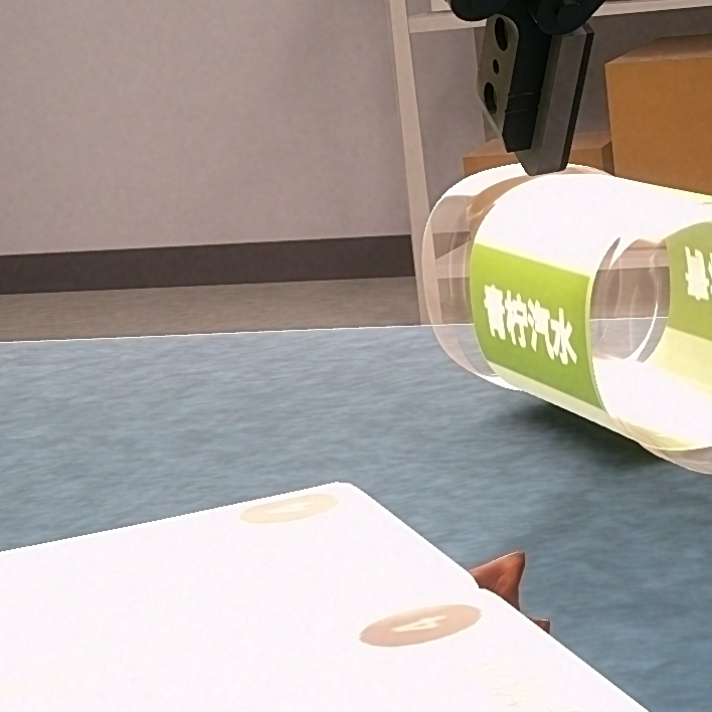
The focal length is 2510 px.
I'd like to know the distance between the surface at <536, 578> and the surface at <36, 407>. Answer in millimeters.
approximately 232 mm
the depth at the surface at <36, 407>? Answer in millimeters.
approximately 672 mm
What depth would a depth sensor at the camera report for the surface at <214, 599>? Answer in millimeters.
approximately 294 mm
